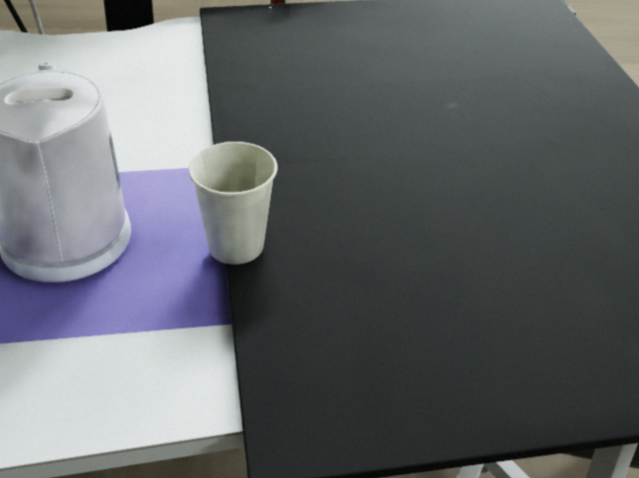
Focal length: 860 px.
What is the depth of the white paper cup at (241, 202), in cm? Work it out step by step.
Actual size: about 12.5 cm
Edges: (226, 142), (256, 257)
Size in pixels = sqrt((256 - 226)^2 + (257 - 142)^2) = 119 px
Depth = focal length * actual size / size in pixels = 860 * 12.5 / 119 = 90.3 cm
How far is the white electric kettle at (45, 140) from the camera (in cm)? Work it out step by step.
Actual size: about 19.6 cm
Edges: (32, 71), (70, 261)
Size in pixels = sqrt((70 - 32)^2 + (261 - 71)^2) = 194 px
Depth = focal length * actual size / size in pixels = 860 * 19.6 / 194 = 86.9 cm
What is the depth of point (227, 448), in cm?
75.7
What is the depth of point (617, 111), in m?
1.17
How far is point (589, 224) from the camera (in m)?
0.97
